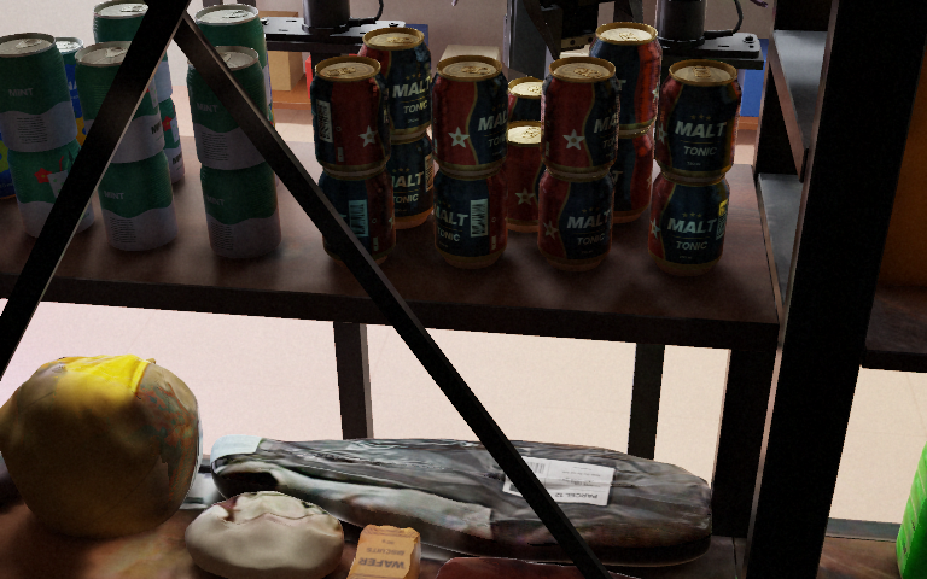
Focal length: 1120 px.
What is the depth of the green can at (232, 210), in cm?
99.7
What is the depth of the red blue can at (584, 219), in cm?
96.9
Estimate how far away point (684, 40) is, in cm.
140.2
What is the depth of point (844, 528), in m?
1.41
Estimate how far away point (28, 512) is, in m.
1.45
